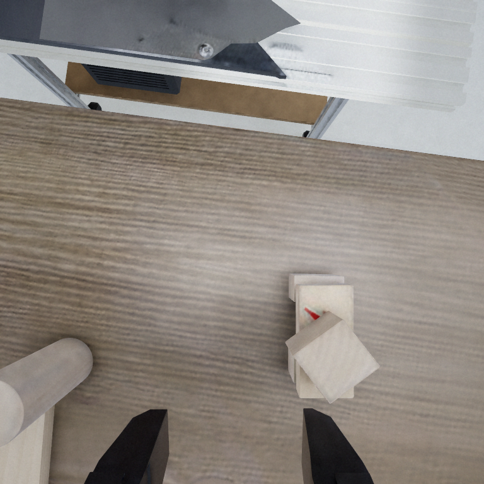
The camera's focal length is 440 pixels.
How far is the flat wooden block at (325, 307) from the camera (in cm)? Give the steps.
Actual span ≈ 3.1 cm
Edge pixels: (295, 308), (353, 307)
Span in the image = √((353 − 295)² + (308 − 307)²) = 58 px
Distance from the camera = focal length × actual span ÷ span in the image = 440 × 3.1 ÷ 58 = 23.5 cm
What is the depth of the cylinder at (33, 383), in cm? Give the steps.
Actual span ≈ 2.9 cm
Edge pixels: (15, 361), (52, 406)
Span in the image = √((52 − 15)² + (406 − 361)²) = 58 px
Distance from the camera = focal length × actual span ÷ span in the image = 440 × 2.9 ÷ 58 = 22.0 cm
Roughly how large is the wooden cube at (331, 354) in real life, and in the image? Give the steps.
Actual span ≈ 3.9 cm
Edge pixels: (308, 325), (355, 385)
Span in the image = √((355 − 308)² + (385 − 325)²) = 76 px
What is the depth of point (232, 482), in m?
0.276
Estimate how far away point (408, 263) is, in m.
0.281
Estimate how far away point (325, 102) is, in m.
0.836
